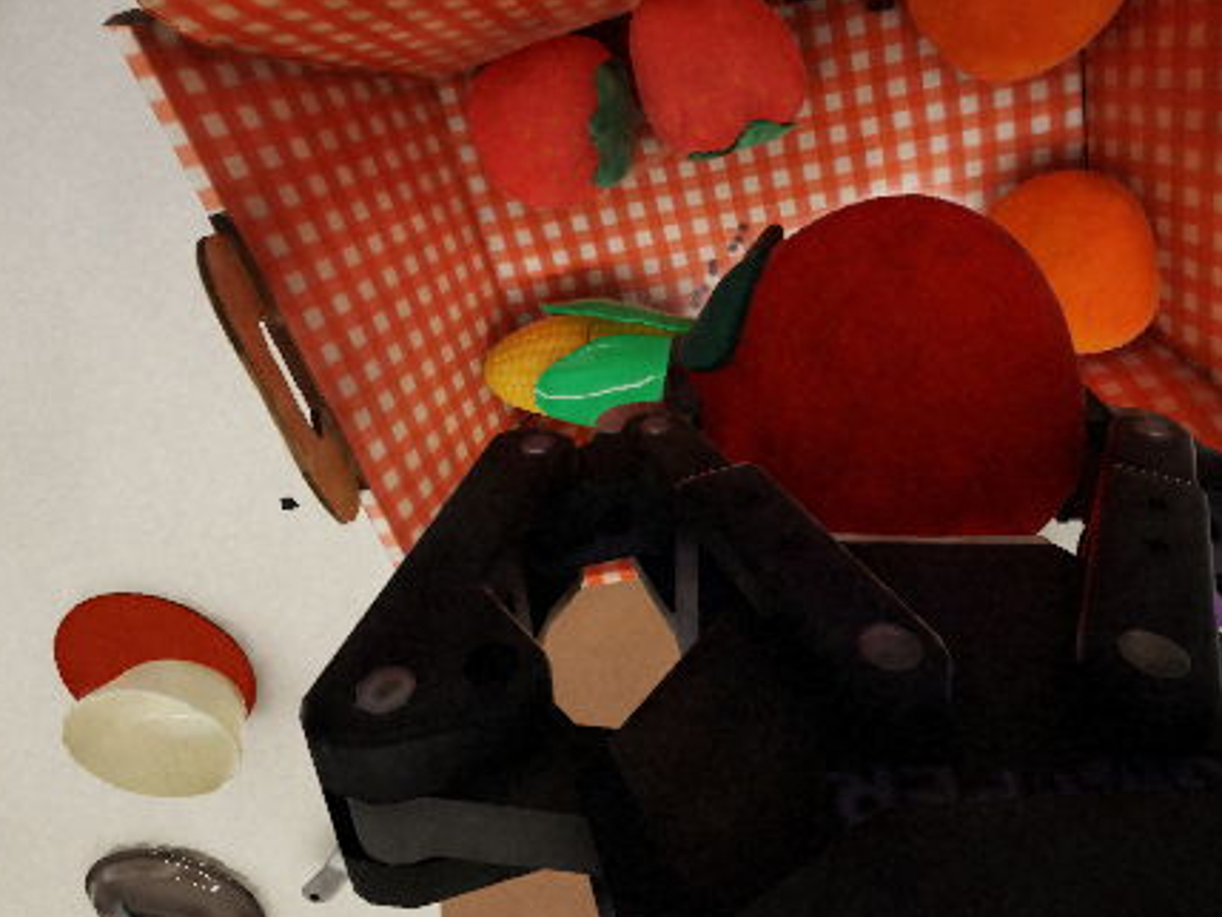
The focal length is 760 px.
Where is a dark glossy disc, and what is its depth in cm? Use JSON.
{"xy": [121, 895], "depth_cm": 46.8}
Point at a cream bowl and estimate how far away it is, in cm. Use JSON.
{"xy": [135, 733], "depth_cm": 39.2}
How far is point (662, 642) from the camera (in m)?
0.313
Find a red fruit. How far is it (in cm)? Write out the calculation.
Position in the image: (702, 41)
Opposite edges: (638, 86), (794, 38)
Size in the image = √((794 − 638)² + (86 − 38)²) = 163 px
True size ≈ 4.7 cm
Distance = focal length × true size ÷ size in the image = 760 × 4.7 ÷ 163 = 21.9 cm
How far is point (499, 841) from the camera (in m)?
0.075
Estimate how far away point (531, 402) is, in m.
0.263
